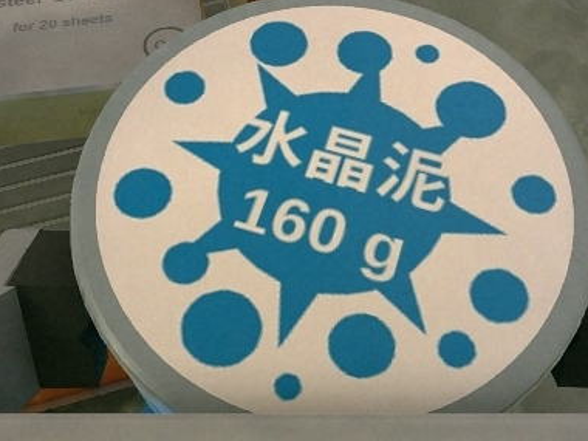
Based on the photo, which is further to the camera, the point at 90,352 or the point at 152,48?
the point at 152,48

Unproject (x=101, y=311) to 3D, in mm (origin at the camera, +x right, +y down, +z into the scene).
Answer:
(-21, 10, 80)

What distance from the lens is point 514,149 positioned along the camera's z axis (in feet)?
0.293

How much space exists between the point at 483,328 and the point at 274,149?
0.108ft

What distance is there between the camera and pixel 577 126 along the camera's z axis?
0.296m

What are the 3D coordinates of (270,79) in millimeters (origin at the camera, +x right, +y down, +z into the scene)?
(-3, -18, 94)

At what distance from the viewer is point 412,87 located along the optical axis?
0.307 ft

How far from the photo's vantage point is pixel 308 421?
2.38 inches

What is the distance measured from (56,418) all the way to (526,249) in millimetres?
54

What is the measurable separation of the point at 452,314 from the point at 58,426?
1.68 inches

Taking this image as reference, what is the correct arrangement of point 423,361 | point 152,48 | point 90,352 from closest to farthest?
point 423,361 → point 90,352 → point 152,48

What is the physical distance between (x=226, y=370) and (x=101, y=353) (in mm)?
33

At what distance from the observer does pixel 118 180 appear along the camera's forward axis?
87 mm

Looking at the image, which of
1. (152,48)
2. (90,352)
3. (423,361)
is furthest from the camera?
(152,48)

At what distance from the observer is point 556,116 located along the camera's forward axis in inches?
3.62

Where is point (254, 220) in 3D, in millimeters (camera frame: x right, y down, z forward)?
(-5, 0, 85)

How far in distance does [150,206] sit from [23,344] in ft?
0.092

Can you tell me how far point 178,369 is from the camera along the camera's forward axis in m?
0.077

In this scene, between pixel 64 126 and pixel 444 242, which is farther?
pixel 64 126

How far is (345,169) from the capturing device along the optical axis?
0.289 feet

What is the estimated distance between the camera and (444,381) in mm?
76

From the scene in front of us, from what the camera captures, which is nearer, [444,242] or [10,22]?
[444,242]

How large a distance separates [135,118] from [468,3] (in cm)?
26.8
